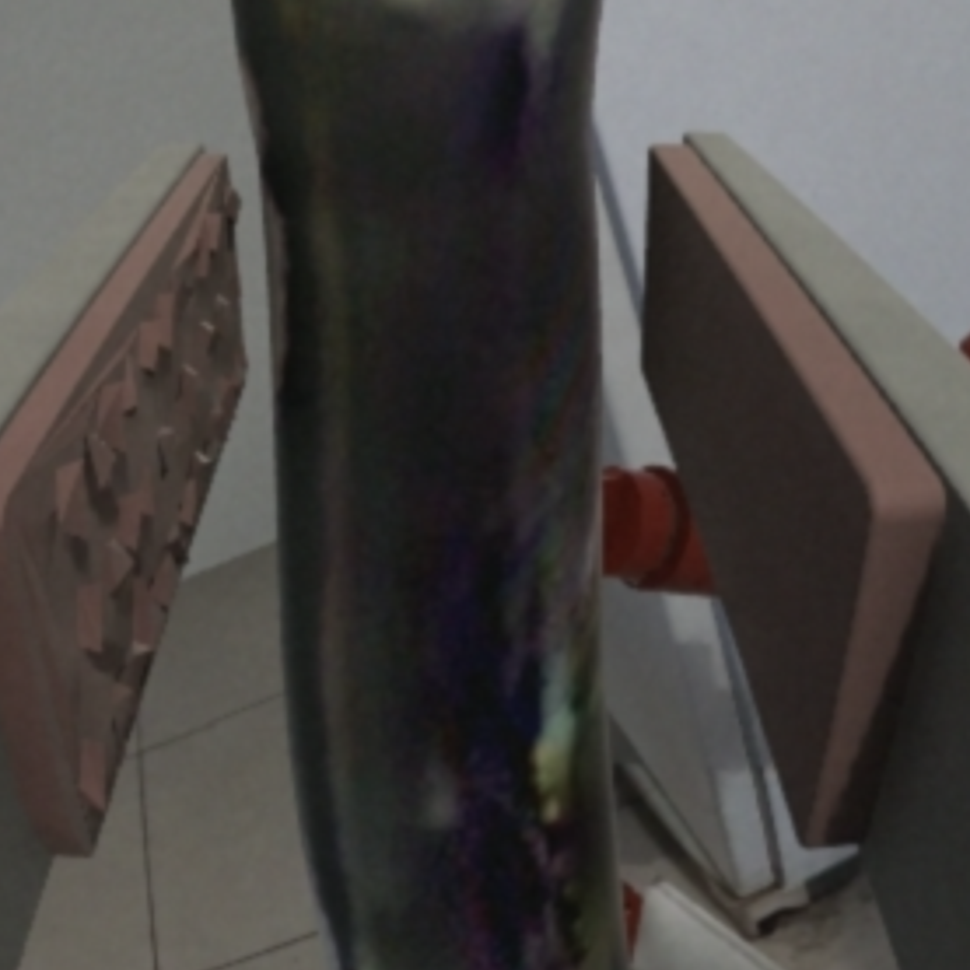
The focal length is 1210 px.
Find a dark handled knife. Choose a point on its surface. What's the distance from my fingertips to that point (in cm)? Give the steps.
Where the fingertips would meet: at (446, 261), depth ≈ 9.6 cm
Dark handled knife: at (446, 905), depth ≈ 9.7 cm
Ahead = object depth - fingertip depth = 9.7 - 9.6 = 0.1 cm
Right of the fingertips ≈ 0.0 cm
Down from the fingertips ≈ 5.4 cm
Straight-line distance = sqrt(ahead^2 + right^2 + down^2) = sqrt(0.1^2 + 0.0^2 + 5.4^2) = 5.4 cm
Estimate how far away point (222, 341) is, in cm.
8.9
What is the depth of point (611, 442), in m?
1.19
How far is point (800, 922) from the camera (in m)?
1.43
